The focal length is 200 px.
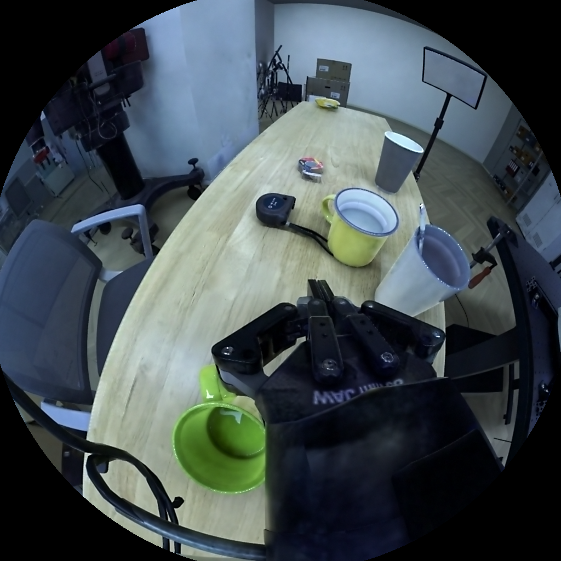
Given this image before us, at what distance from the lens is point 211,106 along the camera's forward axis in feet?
3.269

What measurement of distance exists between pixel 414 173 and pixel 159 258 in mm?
918

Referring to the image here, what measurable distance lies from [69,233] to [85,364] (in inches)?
15.44

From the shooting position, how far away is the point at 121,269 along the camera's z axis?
1.085 meters

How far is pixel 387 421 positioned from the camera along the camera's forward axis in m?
0.031

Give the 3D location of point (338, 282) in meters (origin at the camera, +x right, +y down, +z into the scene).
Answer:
(0.085, 0.004, 0.289)

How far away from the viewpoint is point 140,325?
25.0 centimetres

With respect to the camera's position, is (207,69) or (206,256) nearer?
(206,256)

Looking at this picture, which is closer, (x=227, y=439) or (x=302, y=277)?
(x=227, y=439)

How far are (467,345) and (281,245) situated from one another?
0.758 meters

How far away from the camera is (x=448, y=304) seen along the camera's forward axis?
0.983 m

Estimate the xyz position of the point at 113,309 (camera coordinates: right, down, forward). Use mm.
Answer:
(-534, 92, 484)

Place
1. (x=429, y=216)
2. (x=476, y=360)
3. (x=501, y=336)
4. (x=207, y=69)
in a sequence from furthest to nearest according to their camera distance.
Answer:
(x=429, y=216), (x=207, y=69), (x=476, y=360), (x=501, y=336)

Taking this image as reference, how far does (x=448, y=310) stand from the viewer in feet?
3.168

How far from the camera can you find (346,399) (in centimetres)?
6.2

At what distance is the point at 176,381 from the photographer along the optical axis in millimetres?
217

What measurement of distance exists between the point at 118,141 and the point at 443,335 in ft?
4.868
